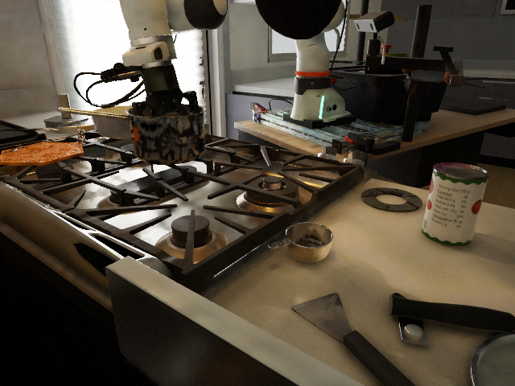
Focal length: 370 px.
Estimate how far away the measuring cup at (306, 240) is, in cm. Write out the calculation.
Actual size ≈ 6.8 cm
Edges: (285, 232), (329, 250)
Apparent size = √((329 − 285)² + (250 − 232)²) = 48 px
Depth = focal length × actual size / apparent size = 370 × 6.8 / 48 = 52.4 cm
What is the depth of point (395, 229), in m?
0.615
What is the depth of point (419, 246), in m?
0.565
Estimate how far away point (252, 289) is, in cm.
46.5
